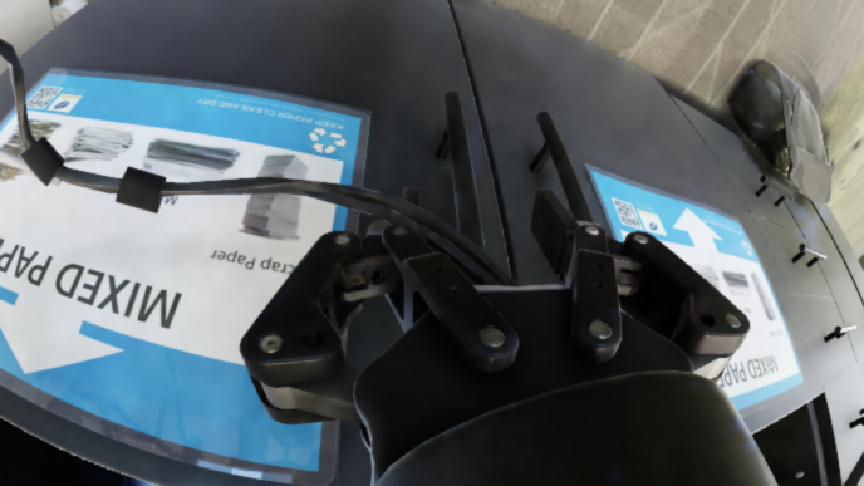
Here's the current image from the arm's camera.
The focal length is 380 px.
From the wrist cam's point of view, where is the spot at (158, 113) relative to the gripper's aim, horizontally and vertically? Left: 19.7 cm, then up: 3.8 cm.
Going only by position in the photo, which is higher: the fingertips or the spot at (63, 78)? The spot at (63, 78).
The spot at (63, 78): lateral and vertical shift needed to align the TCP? Left: 31.0 cm, then up: 7.7 cm.
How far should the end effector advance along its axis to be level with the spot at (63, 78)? 7.3 cm.
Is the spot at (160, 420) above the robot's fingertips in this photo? No.
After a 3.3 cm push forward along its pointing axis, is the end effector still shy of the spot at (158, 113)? Yes.
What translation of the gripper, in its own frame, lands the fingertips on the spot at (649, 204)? Right: 19.2 cm, then down: 5.6 cm, then forward: 12.2 cm.
